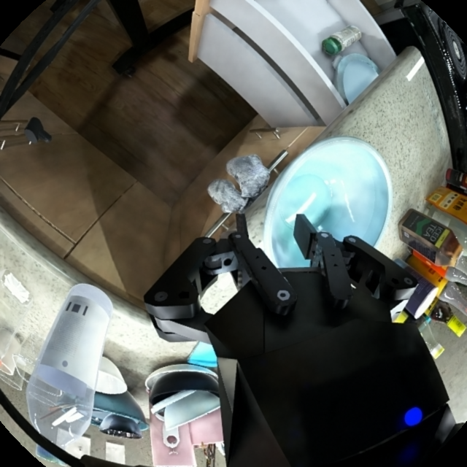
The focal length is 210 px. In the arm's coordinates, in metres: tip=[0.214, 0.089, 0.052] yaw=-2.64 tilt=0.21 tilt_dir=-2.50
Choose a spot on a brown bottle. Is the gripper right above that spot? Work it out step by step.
Brown bottle: pixel (436, 244)
Where the gripper would land: (265, 219)
Error right in the picture ~ 0.350 m
Error up in the picture ~ -0.063 m
Picture right, in the arm's axes = (cos(yaw), sin(yaw)) = (cos(-2.64), sin(-2.64)) = (-0.877, -0.481)
Picture up, in the arm's axes = (-sin(yaw), cos(yaw)) = (0.481, -0.877)
Move = error right * picture right + error up * picture up = 0.350 * (-0.877, -0.481) + (-0.063) * (0.481, -0.877) = (-0.337, -0.113) m
Target = tip + move = (0.214, 0.089) + (-0.337, -0.113) = (-0.123, -0.024) m
Length of the move = sqrt((-0.337)**2 + (-0.113)**2) = 0.355 m
Lined up (within 0.02 m)? 0.355 >= 0.02, so no
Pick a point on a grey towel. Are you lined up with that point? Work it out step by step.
Grey towel: pixel (248, 171)
Where the gripper would land: (265, 219)
Error right in the picture ~ 0.035 m (as if seen from straight overhead; perspective puts the point's pixel left of the landing spot)
Error up in the picture ~ 0.015 m
Picture right, in the arm's axes = (cos(yaw), sin(yaw)) = (cos(-2.64), sin(-2.64)) = (-0.877, -0.481)
Picture up, in the arm's axes = (-sin(yaw), cos(yaw)) = (0.481, -0.877)
Move = error right * picture right + error up * picture up = 0.035 * (-0.877, -0.481) + 0.015 * (0.481, -0.877) = (-0.023, -0.030) m
Target = tip + move = (0.214, 0.089) + (-0.023, -0.030) = (0.191, 0.059) m
Length of the move = sqrt((-0.023)**2 + (-0.030)**2) = 0.038 m
Lined up (within 0.02 m)? 0.038 >= 0.02, so no
